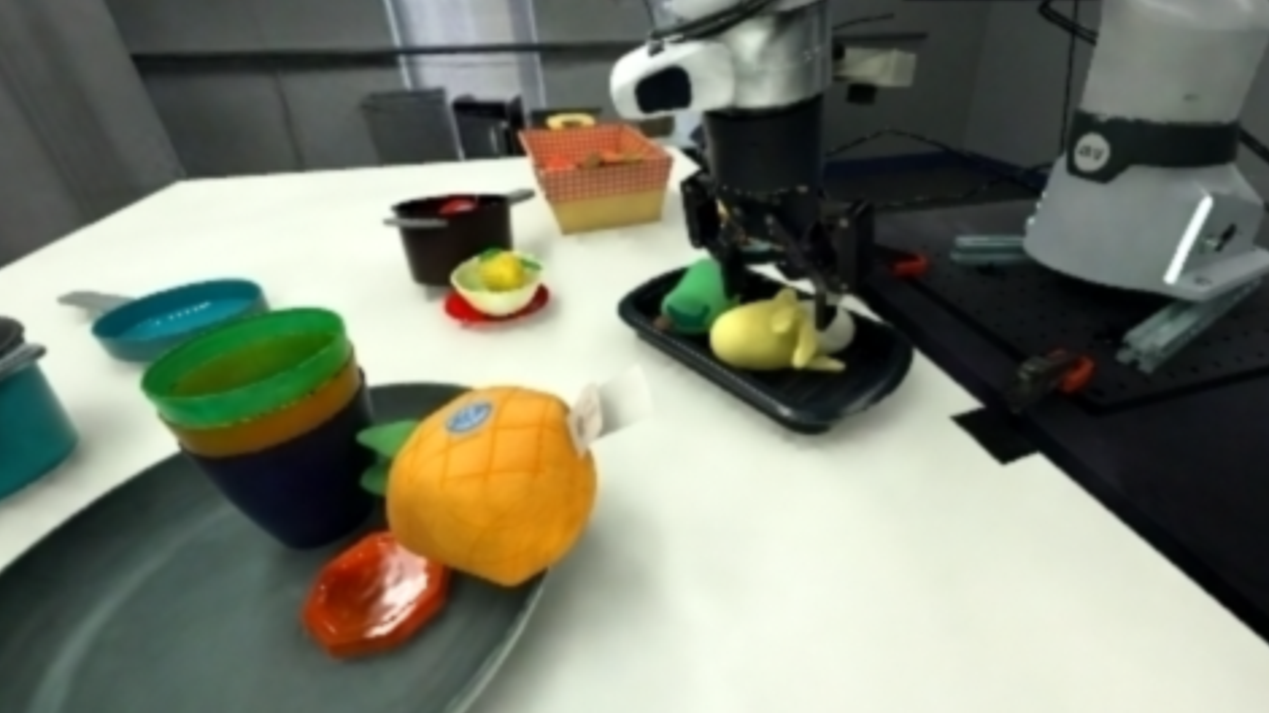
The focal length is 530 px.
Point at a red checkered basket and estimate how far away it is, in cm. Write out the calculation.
Location: (635, 190)
Edges: (537, 178), (674, 160)
Apparent size = sqrt((674 - 537)^2 + (178 - 160)^2) = 138 px
Actual size ≈ 17.8 cm
Depth = focal length * actual size / apparent size = 530 * 17.8 / 138 = 68.4 cm
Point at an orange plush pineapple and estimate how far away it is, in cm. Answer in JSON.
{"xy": [484, 473], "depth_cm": 21.3}
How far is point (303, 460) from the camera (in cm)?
25.6
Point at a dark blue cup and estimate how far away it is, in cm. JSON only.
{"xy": [309, 490], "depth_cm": 26.4}
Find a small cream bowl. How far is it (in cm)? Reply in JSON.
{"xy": [471, 274], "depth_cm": 53.0}
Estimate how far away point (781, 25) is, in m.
0.266
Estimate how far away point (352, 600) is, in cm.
25.4
